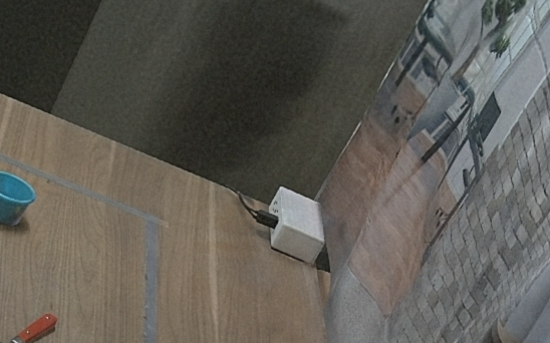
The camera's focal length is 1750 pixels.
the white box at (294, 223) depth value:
2.7 metres
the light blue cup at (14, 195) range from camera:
2.4 metres
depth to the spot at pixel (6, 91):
3.9 metres
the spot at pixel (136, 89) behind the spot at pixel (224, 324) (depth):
1.6 metres
